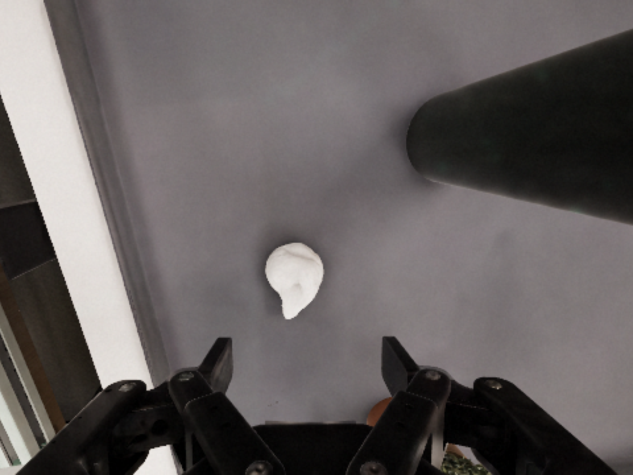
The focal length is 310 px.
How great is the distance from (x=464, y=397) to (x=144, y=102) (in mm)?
277

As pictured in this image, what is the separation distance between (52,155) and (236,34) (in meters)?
0.177

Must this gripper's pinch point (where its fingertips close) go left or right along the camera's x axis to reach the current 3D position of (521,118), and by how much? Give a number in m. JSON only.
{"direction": "right", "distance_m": 0.094}

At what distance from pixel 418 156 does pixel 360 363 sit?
21.1 centimetres

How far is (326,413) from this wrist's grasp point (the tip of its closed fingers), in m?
0.214

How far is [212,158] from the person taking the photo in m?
0.254

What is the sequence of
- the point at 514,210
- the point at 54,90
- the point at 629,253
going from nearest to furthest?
the point at 54,90, the point at 514,210, the point at 629,253

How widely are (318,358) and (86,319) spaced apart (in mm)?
227

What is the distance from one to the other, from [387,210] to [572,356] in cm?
26.9

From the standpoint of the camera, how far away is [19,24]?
0.709ft

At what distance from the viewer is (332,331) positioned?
1.021 ft

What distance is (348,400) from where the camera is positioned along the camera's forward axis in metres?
0.337

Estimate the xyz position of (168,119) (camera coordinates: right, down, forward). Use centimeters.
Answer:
(-11.9, -9.4, 24.2)

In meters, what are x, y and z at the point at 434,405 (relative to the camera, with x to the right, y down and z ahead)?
(0.035, 0.050, 0.095)

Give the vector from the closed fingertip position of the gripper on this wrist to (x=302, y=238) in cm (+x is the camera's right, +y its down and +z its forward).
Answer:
(-0.7, -5.8, 11.0)

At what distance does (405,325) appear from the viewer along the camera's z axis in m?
0.317

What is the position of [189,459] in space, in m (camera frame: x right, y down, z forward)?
(-0.039, 0.067, 0.092)

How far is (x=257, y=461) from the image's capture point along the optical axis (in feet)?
0.231

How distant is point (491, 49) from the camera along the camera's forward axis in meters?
0.256

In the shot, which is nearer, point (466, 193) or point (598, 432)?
point (466, 193)

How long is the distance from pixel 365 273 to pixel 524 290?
6.37 inches

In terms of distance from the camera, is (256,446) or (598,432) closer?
(256,446)

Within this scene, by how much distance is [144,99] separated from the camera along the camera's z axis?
9.32 inches

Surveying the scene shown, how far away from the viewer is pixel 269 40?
0.236m

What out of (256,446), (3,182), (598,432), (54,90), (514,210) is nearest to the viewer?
(256,446)

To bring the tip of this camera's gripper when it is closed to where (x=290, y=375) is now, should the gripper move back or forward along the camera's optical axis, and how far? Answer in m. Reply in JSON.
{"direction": "forward", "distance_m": 0.150}

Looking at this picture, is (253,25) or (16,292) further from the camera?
(16,292)
